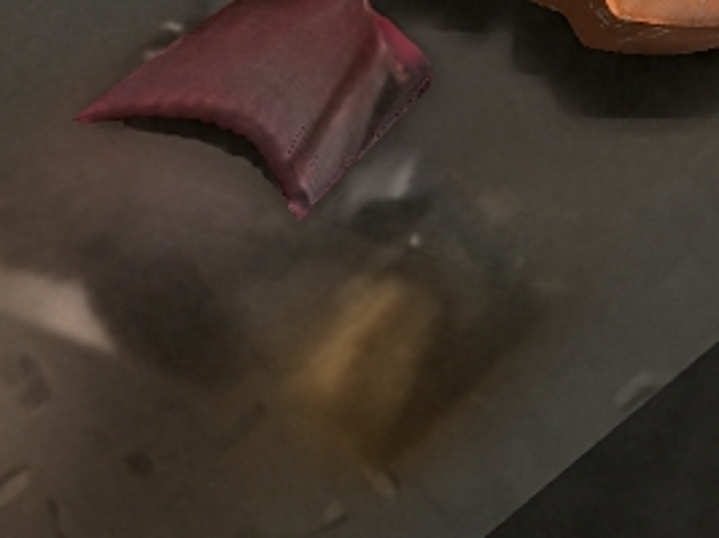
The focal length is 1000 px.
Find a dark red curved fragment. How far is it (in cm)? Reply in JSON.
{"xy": [316, 103], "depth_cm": 75.1}
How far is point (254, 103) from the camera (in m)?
0.746
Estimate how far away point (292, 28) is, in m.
0.739
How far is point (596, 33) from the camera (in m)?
0.774
